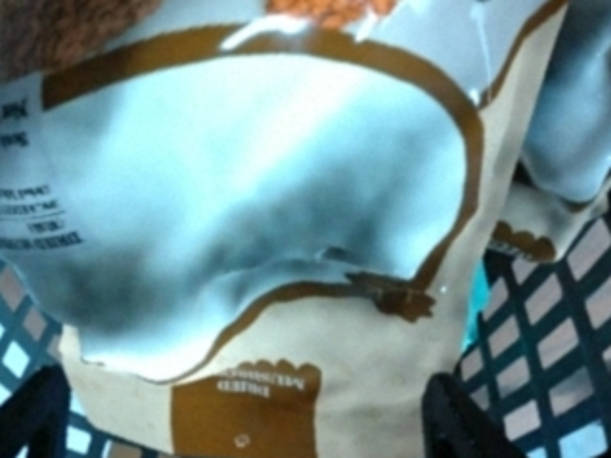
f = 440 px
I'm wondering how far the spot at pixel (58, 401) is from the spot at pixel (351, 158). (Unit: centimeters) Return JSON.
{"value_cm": 9.6}

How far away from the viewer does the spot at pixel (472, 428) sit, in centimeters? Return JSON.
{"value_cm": 8.1}

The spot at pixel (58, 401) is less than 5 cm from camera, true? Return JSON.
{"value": false}

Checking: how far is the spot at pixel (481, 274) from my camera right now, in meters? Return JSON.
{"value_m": 0.182}

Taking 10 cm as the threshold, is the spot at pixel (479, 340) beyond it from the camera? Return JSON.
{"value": true}

